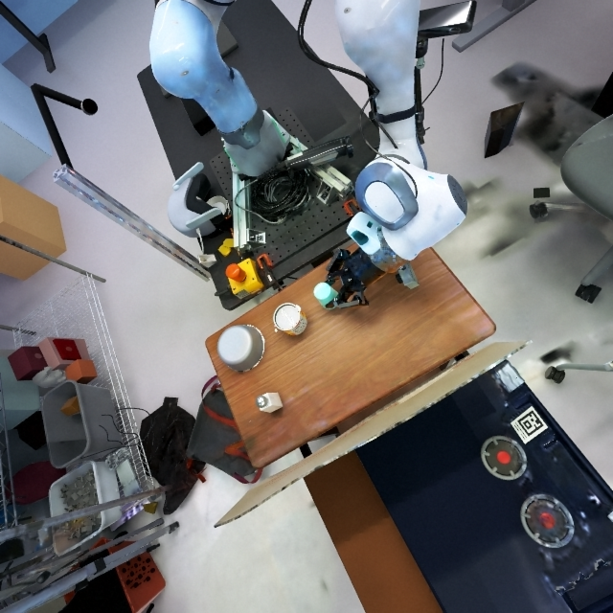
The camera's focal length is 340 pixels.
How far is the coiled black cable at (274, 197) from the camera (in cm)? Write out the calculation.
Physical size ≈ 16.0 cm
Edges: (252, 207), (307, 183)
Apparent size = √((307 − 252)² + (207 − 183)²) = 60 px
Distance = focal length × physical size ÷ apparent size = 340 × 16.0 ÷ 60 = 90.7 cm
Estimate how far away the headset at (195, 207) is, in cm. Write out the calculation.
Physical size ≈ 19.7 cm
Edges: (177, 180), (215, 237)
Apparent size = √((215 − 177)² + (237 − 180)²) = 69 px
Distance = focal length × physical size ÷ apparent size = 340 × 19.7 ÷ 69 = 97.1 cm
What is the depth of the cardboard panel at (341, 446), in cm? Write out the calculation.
Physical size ≈ 61.5 cm
Edges: (213, 525), (512, 342)
Apparent size = √((512 − 213)² + (525 − 342)²) = 351 px
Distance = focal length × physical size ÷ apparent size = 340 × 61.5 ÷ 351 = 59.6 cm
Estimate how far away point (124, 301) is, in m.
2.040
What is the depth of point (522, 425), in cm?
69.8
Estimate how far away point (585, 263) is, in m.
1.337
